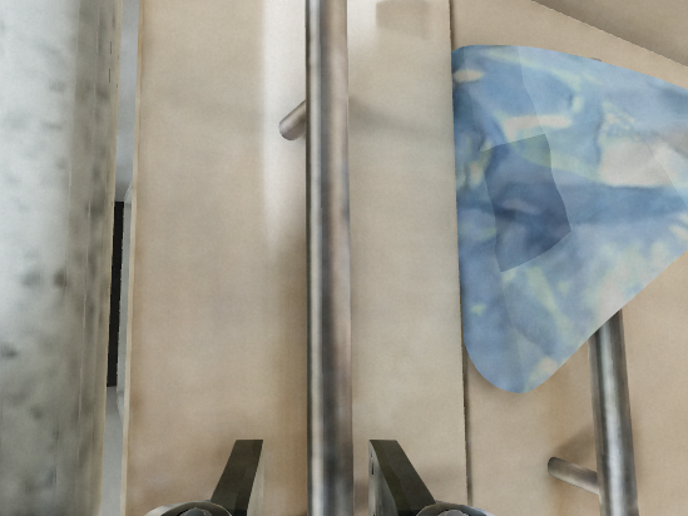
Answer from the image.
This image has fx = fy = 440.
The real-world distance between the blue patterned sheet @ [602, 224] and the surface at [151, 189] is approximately 0.143 meters.
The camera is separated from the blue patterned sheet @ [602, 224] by 0.152 meters.
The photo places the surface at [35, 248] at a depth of 0.079 meters.
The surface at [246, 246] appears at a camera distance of 0.131 meters.
